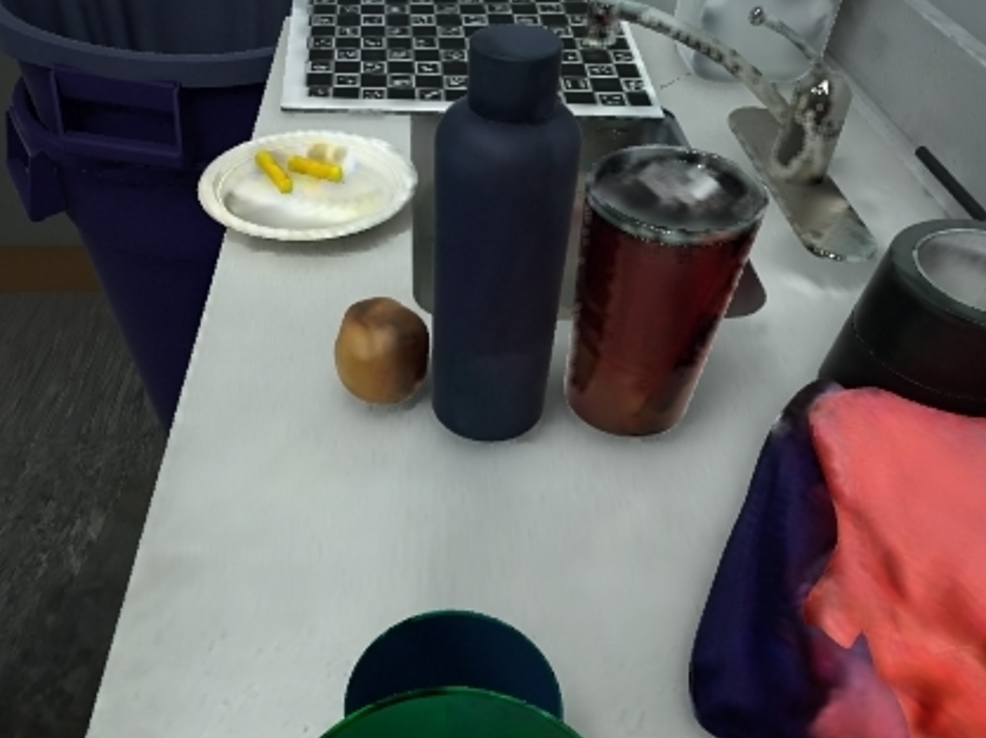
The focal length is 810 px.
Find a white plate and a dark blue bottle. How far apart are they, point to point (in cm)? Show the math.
White plate: pixel (310, 218), depth: about 66.7 cm
Dark blue bottle: pixel (531, 189), depth: about 37.2 cm
Difference across the image: about 16.9 cm
Depth difference = 66.7 - 37.2 = 29.5 cm
Straight-line distance = sqrt(difference across the image^2 + depth difference^2) = sqrt(16.9^2 + 29.5^2) = 34.0 cm
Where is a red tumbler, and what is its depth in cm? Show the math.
Location: (652, 310)
Edges: (571, 311), (716, 334)
Span in the image = sqrt((716 - 571)^2 + (334 - 311)^2) = 147 px
True span: about 8.1 cm
Distance = focal length * true span / span in the image = 810 * 8.1 / 147 = 44.6 cm
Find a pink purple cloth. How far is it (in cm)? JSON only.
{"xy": [833, 713], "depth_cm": 35.6}
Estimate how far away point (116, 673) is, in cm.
38.8
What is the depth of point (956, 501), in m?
0.42
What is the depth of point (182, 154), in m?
1.06
